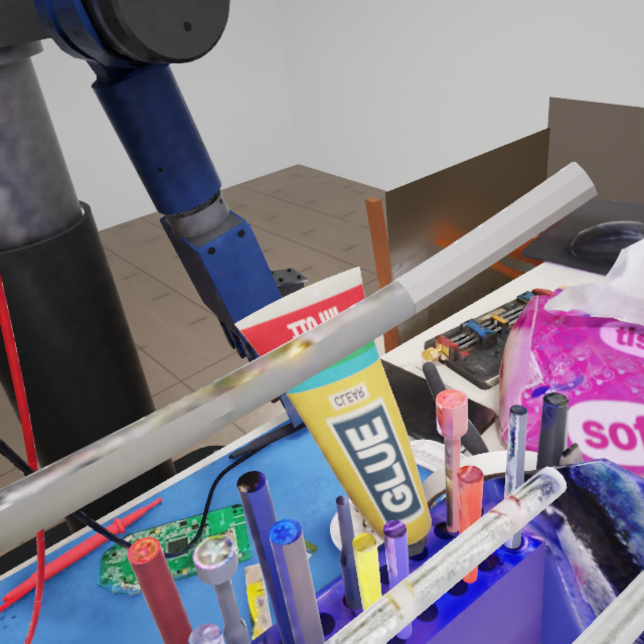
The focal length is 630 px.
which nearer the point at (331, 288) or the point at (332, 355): the point at (332, 355)
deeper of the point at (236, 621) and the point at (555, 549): the point at (555, 549)
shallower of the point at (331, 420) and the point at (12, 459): the point at (12, 459)
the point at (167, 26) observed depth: 29.6 centimeters
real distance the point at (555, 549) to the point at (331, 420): 14.9 centimeters
